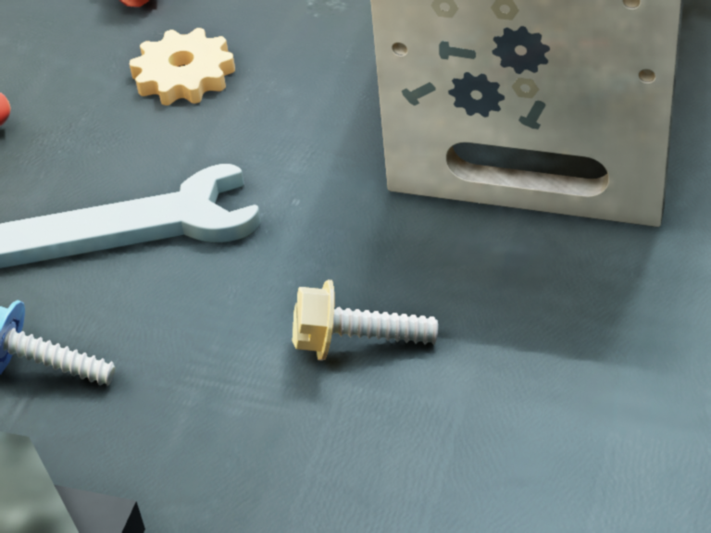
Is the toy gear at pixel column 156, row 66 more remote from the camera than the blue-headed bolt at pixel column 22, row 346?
Yes.
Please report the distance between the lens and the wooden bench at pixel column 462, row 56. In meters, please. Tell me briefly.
Approximately 0.622 m.
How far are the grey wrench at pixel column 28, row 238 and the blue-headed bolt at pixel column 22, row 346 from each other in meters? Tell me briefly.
Roughly 0.075 m.
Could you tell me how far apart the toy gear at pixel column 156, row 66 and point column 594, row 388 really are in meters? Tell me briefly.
Around 0.298 m.
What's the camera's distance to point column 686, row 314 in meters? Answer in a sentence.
It's 0.623 m away.
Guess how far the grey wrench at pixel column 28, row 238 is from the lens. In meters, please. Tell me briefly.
About 0.672 m.
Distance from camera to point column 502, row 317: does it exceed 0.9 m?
No.
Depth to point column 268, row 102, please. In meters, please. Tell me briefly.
About 0.746 m from the camera.
